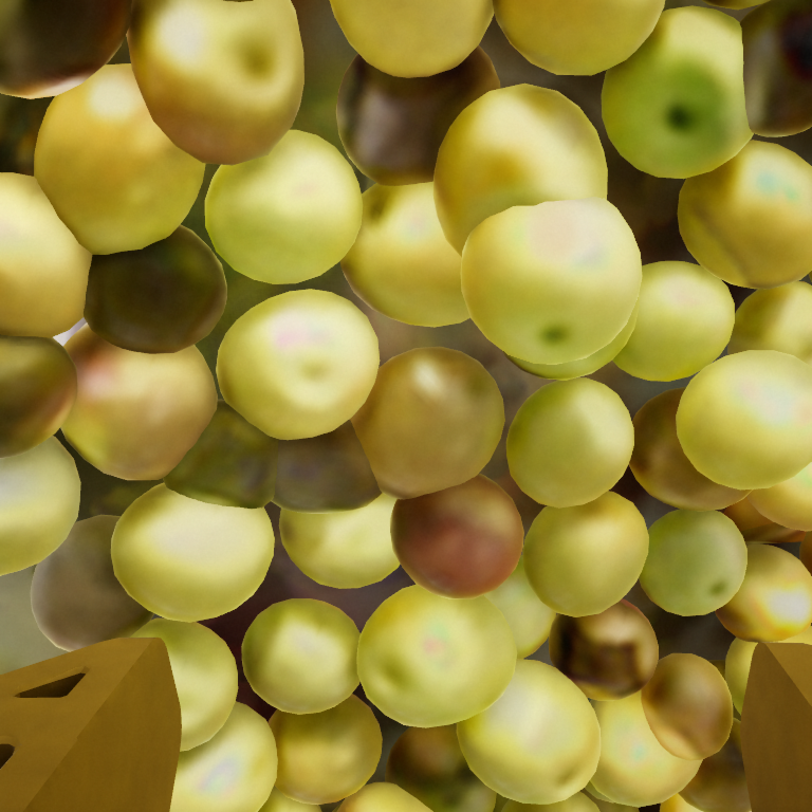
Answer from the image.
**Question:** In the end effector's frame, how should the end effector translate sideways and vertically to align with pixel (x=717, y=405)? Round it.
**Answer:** The sideways and vertical offset from the gripper's axis to pixel (x=717, y=405) is 7 cm right and 5 cm down.

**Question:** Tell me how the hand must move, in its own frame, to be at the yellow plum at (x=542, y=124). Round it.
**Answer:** Using the gripper's own axes, the move from the fingertips to the yellow plum at (x=542, y=124) is 2 cm right, 2 cm up and 12 cm forward.

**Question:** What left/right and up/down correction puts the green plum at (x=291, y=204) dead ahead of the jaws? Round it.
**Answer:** 4 cm left and 0 cm up, roughly.

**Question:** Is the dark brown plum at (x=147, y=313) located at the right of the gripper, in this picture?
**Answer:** no

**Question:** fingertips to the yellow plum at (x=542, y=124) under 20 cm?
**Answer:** yes

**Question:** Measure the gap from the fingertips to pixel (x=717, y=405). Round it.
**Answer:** 16 cm, roughly.

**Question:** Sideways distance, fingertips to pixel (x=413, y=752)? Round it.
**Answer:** Roughly 1 cm left.

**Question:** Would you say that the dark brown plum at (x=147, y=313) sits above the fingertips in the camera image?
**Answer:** Yes.

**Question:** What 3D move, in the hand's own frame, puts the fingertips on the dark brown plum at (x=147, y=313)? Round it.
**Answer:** Measured from the fingertips in the gripper's own frame, the dark brown plum at (x=147, y=313) lies 7 cm left, 2 cm down and 11 cm forward.

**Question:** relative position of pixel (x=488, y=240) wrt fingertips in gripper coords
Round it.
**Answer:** 1 cm right, 0 cm up and 11 cm forward, relative to the hand.

